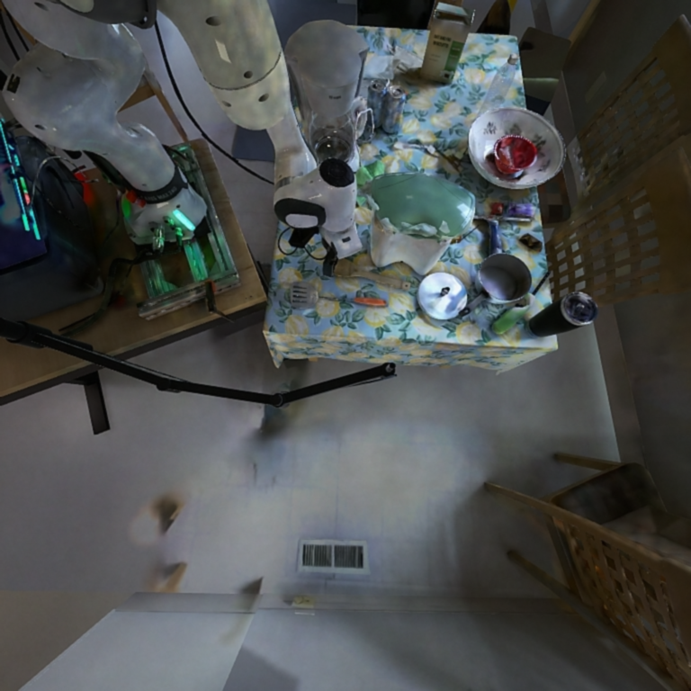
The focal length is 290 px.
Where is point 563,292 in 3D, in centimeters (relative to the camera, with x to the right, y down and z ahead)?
(133.8, -32.3, 174.8)

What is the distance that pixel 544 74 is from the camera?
148.4cm

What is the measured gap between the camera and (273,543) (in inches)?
54.45

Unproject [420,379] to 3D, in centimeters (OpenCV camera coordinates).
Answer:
(42.1, 18.9, 159.7)

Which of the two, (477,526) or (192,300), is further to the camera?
(477,526)

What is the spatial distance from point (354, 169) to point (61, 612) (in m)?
2.267

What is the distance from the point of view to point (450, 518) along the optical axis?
1429 millimetres

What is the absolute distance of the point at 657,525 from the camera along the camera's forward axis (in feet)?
3.129

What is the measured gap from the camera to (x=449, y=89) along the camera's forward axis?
111.3 cm

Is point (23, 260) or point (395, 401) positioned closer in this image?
point (23, 260)

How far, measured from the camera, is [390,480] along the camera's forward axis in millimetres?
1466

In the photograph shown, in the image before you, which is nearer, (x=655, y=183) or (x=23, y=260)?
(x=23, y=260)

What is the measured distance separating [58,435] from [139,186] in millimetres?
1548

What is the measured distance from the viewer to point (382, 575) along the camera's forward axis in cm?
136.2

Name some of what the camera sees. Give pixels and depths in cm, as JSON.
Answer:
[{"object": "chair", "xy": [672, 62], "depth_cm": 100.2}, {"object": "red bowl", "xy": [519, 144], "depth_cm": 99.0}, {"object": "wooden utensil", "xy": [342, 269], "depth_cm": 90.8}, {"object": "coffee maker", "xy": [332, 50], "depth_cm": 71.5}, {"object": "pot lid", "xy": [444, 303], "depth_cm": 86.6}]

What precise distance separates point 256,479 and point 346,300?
1095 mm

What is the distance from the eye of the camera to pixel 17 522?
1.379 metres

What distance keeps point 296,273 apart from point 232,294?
20.9 cm
